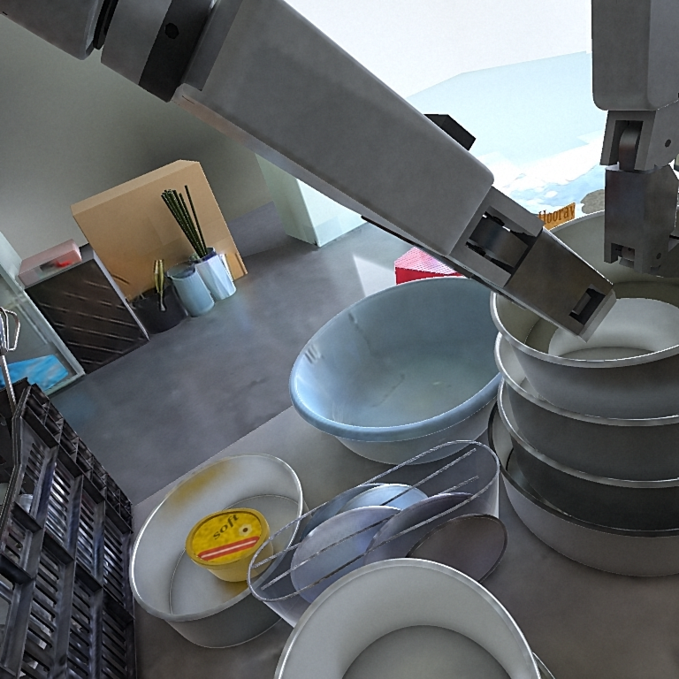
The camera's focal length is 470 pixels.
<question>How far is the silver round cake pan at 149,583 from me, looking through this camera in centimeters?</question>
<answer>49.6 centimeters</answer>
<question>What depth does the camera see the point at 631,422 at in centimeters?</question>
<answer>32.4 centimeters</answer>
<question>What's the z-distance of the yellow oval tub at 226,556 from the camera in centimeters?</question>
<answer>48.9 centimeters</answer>
<question>What's the depth to the black plastic crate at 107,527 in centimeters?</question>
<answer>58.0 centimeters</answer>
<question>how far is the yellow oval tub at 226,556 from the black plastic crate at 107,527 in real life
Answer in centimeters.</question>
<answer>19.3 centimeters</answer>
<question>Estimate the camera's range to the point at 134,72. Answer in centimeters.</question>
<answer>19.1 centimeters</answer>
